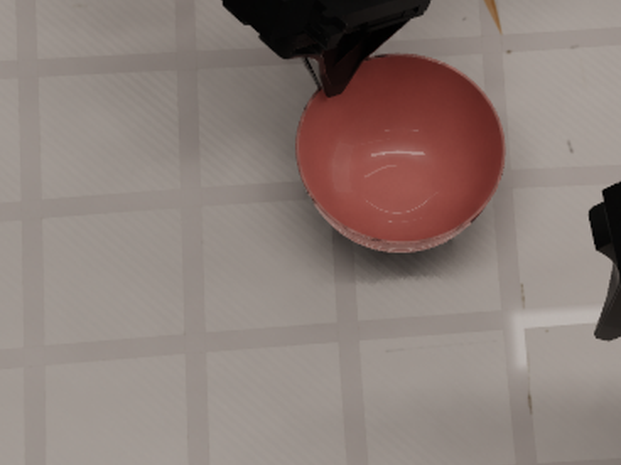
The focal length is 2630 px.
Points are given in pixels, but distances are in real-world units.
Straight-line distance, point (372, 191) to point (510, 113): 0.10 m.
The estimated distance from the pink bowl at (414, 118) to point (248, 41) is 0.12 m.
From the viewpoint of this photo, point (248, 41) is 1.56 m away.
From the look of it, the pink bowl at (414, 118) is 1.51 m from the camera.
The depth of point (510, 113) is 1.54 m.
